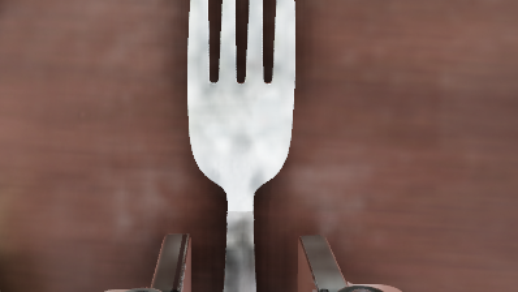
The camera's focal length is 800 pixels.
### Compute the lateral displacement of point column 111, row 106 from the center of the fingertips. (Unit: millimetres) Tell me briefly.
It's 34 millimetres left.

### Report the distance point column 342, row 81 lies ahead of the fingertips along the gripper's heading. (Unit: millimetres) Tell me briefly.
Close to 7 millimetres.

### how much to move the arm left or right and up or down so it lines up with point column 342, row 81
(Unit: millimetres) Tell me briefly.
Move the gripper 25 millimetres right and 48 millimetres up.

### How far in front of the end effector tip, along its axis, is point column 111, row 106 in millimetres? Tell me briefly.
Around 7 millimetres to go.

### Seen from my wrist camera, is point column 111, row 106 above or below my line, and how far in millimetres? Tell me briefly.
Target offset 41 millimetres up.

